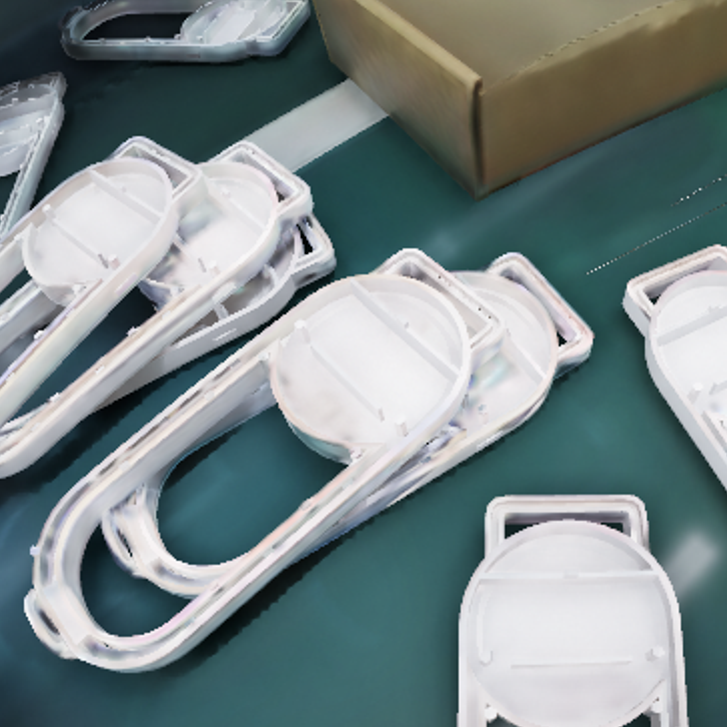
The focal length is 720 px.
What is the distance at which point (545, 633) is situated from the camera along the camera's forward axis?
0.632 ft

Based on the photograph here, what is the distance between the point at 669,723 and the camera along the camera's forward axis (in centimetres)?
17.1

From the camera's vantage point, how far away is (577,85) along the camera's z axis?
27.1cm

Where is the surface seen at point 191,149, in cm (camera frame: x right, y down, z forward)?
(-8.8, -10.5, 34.2)

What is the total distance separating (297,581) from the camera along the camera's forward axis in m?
0.22

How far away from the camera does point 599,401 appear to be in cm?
23.5

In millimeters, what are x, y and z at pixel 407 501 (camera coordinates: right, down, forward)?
(14, 44, 227)

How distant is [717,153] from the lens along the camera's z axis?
0.29 m

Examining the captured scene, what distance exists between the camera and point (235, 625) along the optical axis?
21.3cm

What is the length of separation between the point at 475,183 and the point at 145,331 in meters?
0.14

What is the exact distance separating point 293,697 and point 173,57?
340 millimetres

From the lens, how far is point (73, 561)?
0.692 feet

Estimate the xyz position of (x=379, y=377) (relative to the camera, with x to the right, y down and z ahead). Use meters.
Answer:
(0.005, 0.004, 0.230)

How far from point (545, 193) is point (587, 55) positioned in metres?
0.06

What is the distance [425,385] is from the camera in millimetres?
226

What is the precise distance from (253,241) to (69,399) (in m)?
0.09

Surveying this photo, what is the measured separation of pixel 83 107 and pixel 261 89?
11.1 cm
